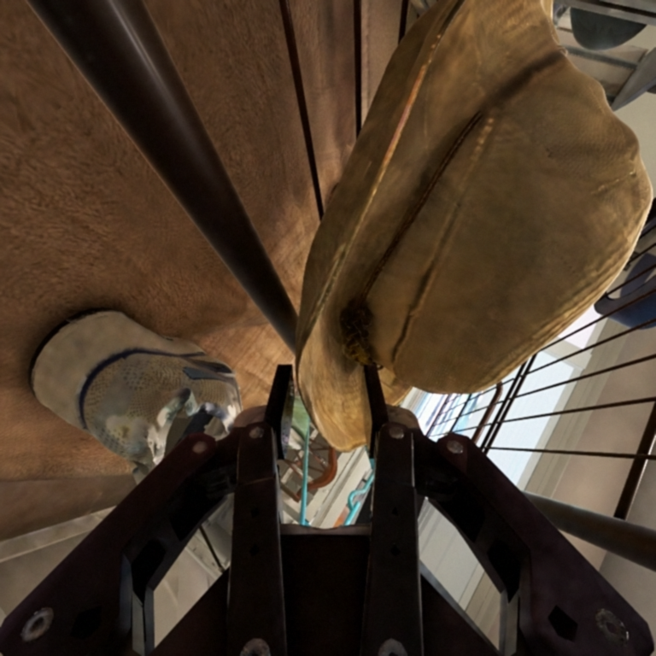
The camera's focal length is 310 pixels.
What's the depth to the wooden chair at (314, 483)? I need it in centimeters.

Its depth is about 169.2 cm.

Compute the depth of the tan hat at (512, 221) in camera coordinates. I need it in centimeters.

Looks like 13.3 cm.

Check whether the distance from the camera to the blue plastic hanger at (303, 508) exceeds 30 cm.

yes

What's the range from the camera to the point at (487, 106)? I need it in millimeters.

It's roughly 130 mm from the lens.

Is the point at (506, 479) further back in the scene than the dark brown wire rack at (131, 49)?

yes

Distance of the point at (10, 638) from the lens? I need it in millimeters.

It's roughly 63 mm from the lens.

